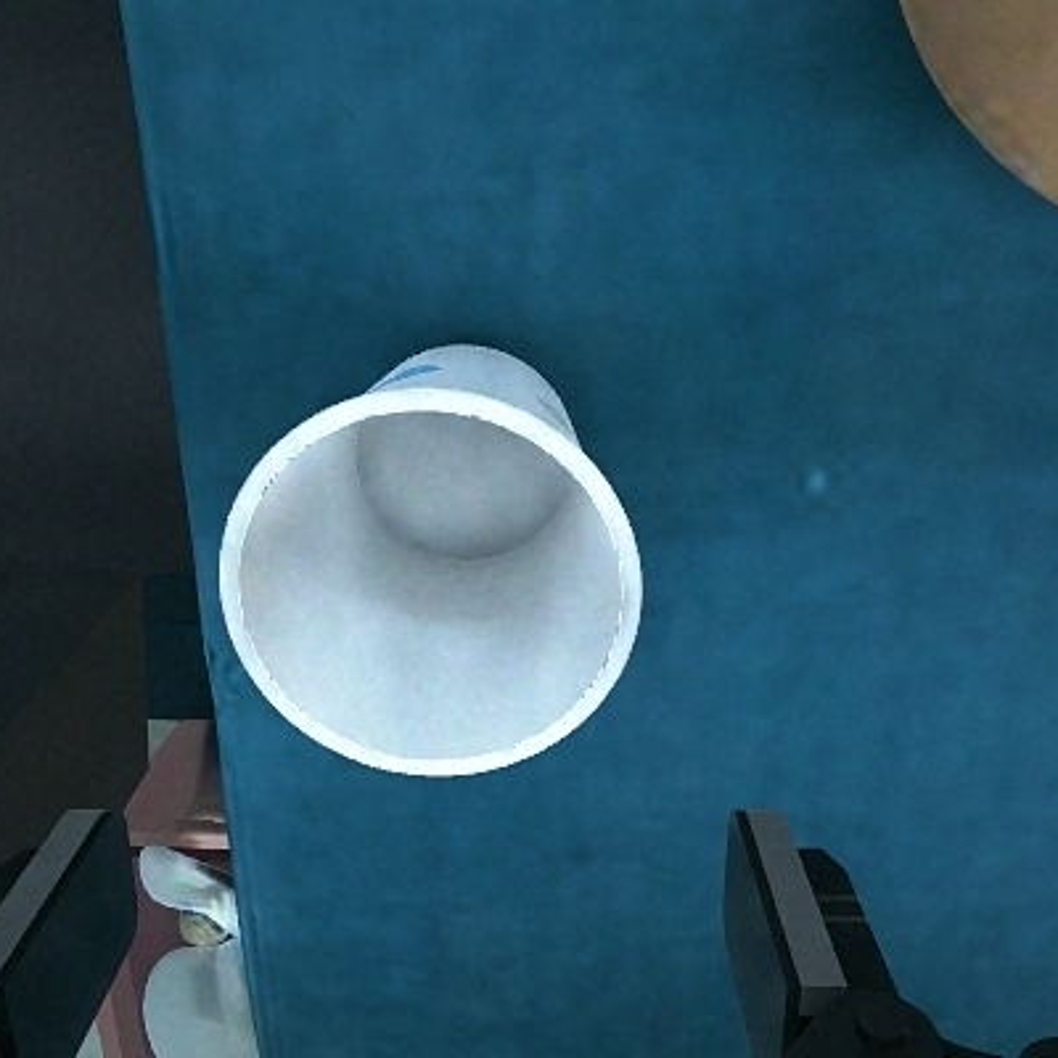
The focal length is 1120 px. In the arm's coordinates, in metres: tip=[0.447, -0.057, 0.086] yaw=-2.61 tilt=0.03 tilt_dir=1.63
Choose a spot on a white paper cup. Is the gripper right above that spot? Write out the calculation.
White paper cup: pixel (480, 567)
Spot straight below the gripper: (481, 544)
Error right in the image ≈ 0.001 m
Error up in the image ≈ -0.004 m
Image right, in the arm's axes = (cos(yaw), sin(yaw)) = (cos(-2.61), sin(-2.61)) = (-0.862, -0.507)
Image up, in the arm's axes = (-sin(yaw), cos(yaw)) = (0.507, -0.862)
Move = error right × image right + error up × image up = 0.001 × (-0.862, -0.507) + (-0.004) × (0.507, -0.862) = (-0.003, 0.003) m
Target = tip + move = (0.447, -0.057) + (-0.003, 0.003) = (0.444, -0.054) m
Distance to move = √((-0.003)² + 0.003²) = 0.004 m
Lined up (within 0.02 m)? 0.004 < 0.02, so yes
